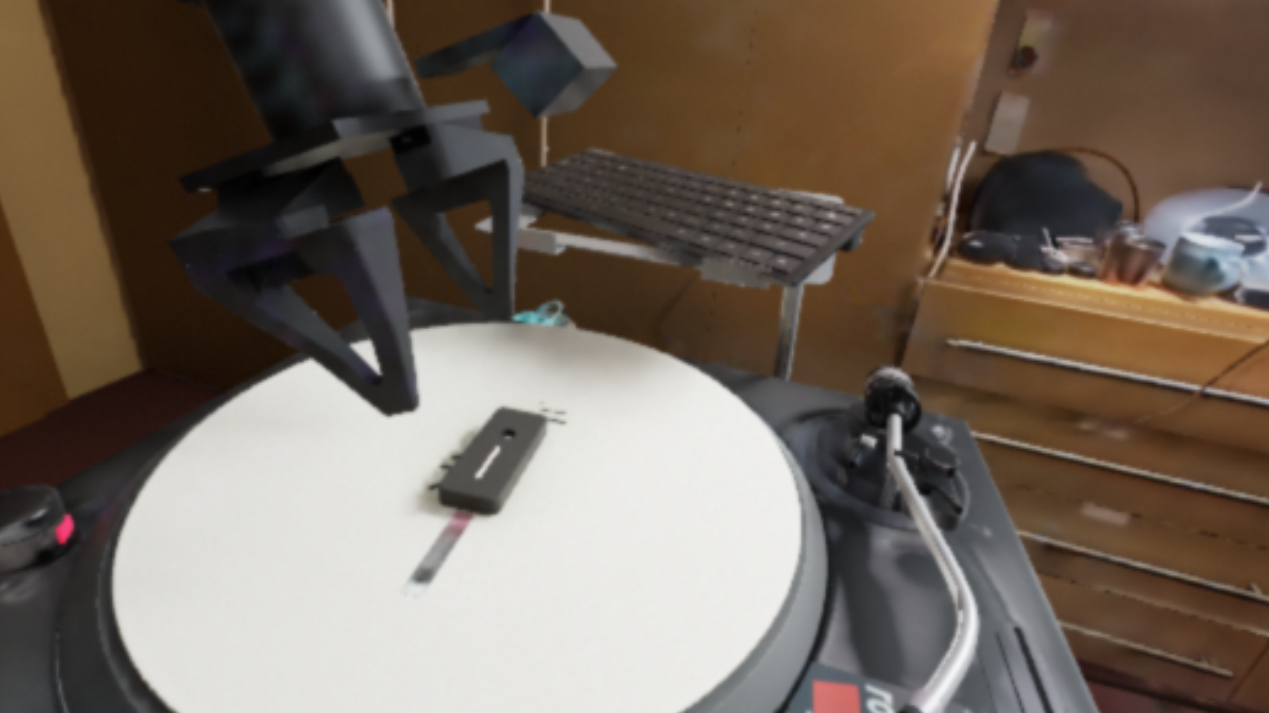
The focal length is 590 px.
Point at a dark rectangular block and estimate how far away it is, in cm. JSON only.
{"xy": [481, 476], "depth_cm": 26.8}
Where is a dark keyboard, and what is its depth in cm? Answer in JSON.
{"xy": [616, 204], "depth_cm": 43.8}
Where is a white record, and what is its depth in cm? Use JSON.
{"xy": [319, 584], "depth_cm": 21.9}
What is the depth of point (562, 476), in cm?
29.0
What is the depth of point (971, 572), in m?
0.29
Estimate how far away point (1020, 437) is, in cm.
114.8
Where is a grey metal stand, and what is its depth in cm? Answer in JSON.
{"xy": [731, 270], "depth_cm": 34.8}
